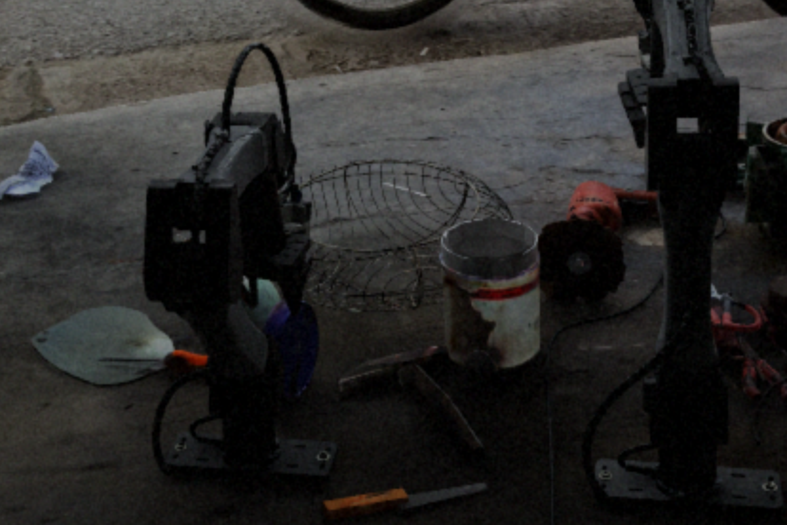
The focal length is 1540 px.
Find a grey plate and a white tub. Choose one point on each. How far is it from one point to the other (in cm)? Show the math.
Grey plate: at (65, 341), depth ≈ 214.1 cm
White tub: at (502, 252), depth ≈ 203.8 cm
Gap across the image ≈ 60.7 cm
Depth gap = 214.1 - 203.8 = 10.3 cm
Distance = √(gap across the image² + depth gap²) = √(60.7² + 10.3²) = 61.6 cm
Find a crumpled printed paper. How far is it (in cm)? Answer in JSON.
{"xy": [29, 183], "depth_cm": 264.0}
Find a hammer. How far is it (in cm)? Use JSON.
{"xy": [430, 394], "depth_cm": 190.7}
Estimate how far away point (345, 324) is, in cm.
212.9
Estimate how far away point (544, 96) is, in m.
2.836
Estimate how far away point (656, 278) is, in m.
2.173
